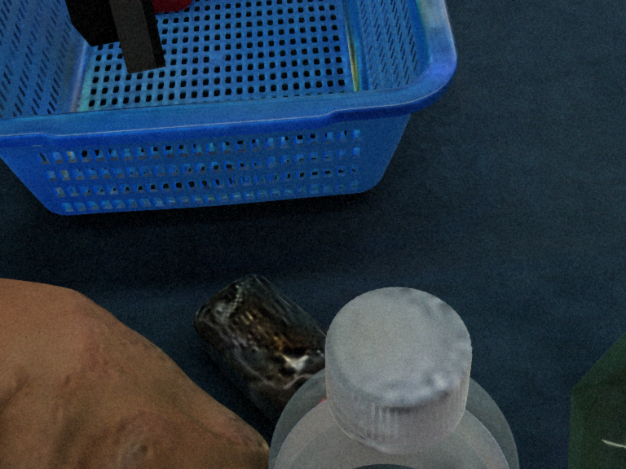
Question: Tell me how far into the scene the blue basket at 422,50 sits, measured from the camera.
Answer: ~46.0 centimeters.

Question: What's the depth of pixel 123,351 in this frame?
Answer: ~33.8 centimeters.

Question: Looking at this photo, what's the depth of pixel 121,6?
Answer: ~14.5 centimeters.

